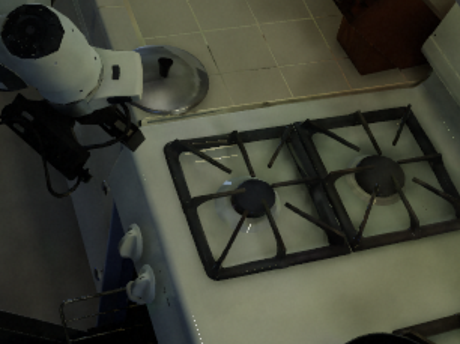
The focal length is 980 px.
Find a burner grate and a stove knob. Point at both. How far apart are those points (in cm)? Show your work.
Burner grate: pixel (284, 259), depth: about 146.1 cm
Stove knob: pixel (140, 284), depth: about 145.7 cm
Offset across the image: about 21.7 cm
Depth offset = 146.1 - 145.7 = 0.4 cm
Straight-line distance = sqrt(offset across the image^2 + depth offset^2) = sqrt(21.7^2 + 0.4^2) = 21.7 cm
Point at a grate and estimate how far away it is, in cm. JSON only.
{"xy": [415, 233], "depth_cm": 154.9}
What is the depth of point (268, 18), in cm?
182.9
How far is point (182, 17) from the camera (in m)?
1.788
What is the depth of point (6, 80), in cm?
118.2
